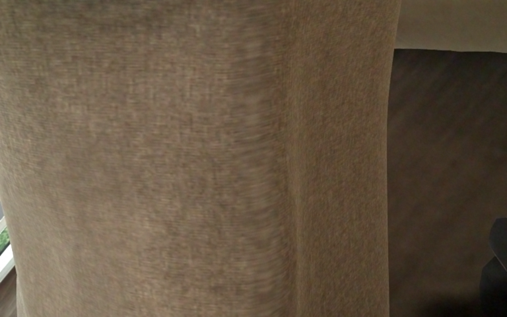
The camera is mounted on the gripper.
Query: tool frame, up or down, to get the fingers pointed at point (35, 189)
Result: down
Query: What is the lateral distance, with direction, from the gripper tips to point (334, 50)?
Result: right 0.026 metres
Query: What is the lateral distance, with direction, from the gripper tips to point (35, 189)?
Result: left 0.049 metres
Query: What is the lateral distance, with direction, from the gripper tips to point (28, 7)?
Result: left 0.042 metres
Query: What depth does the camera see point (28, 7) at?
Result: approximately 0.106 metres
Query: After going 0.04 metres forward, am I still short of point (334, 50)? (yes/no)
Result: yes
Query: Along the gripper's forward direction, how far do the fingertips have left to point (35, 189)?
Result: approximately 0.045 metres
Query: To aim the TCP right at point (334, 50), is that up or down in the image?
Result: up
